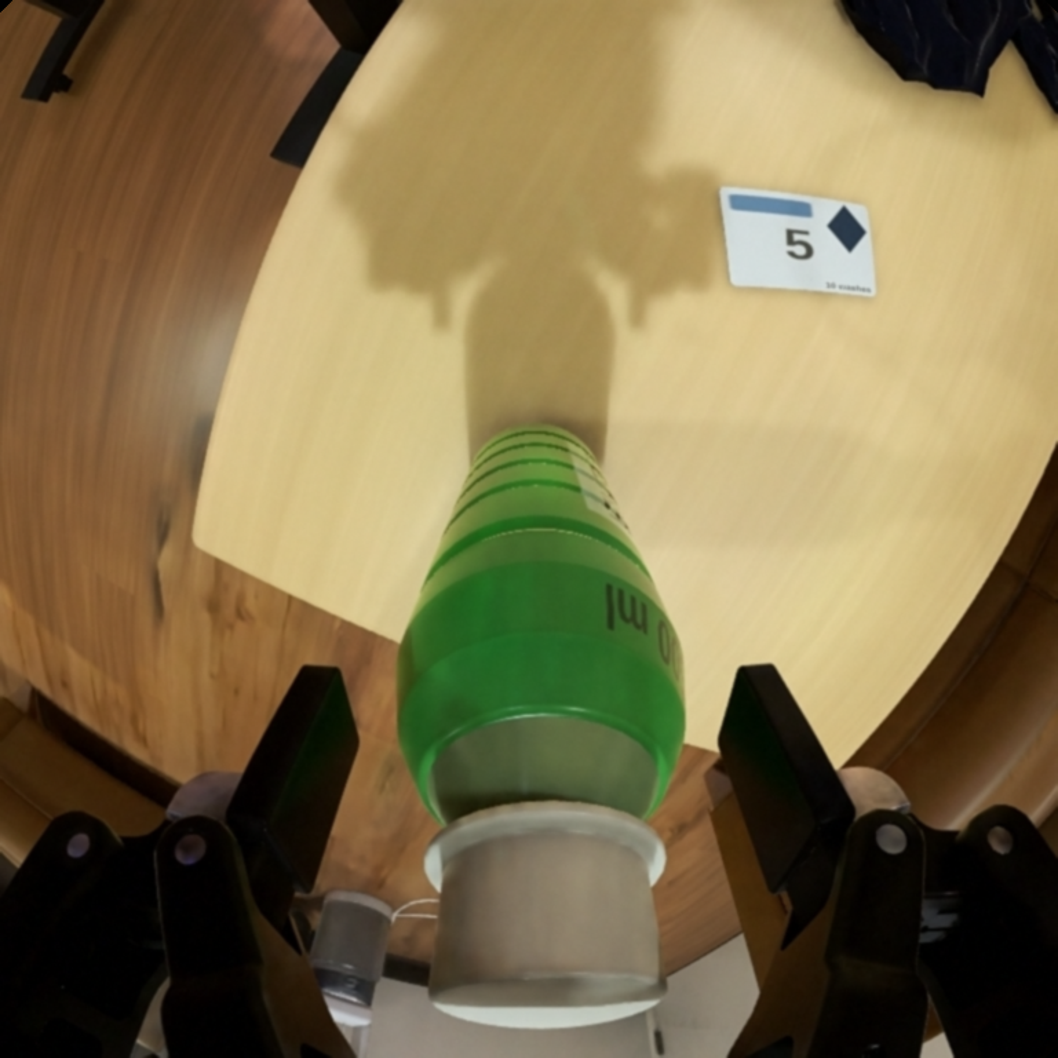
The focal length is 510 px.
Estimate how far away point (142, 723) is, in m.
0.917
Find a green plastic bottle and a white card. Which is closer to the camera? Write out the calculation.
Green plastic bottle: at (540, 617), depth ≈ 8.1 cm
White card: at (774, 252), depth ≈ 19.5 cm
Depths: 8.1 < 19.5
Closer: green plastic bottle
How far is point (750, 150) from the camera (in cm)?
17.8
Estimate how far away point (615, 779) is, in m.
0.068
